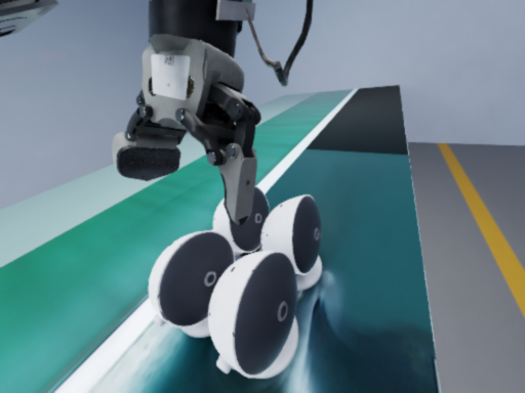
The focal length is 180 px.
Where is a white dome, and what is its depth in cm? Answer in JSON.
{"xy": [263, 322], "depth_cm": 16.1}
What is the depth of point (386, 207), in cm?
42.3
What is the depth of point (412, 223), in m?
0.373
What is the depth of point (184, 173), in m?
0.742
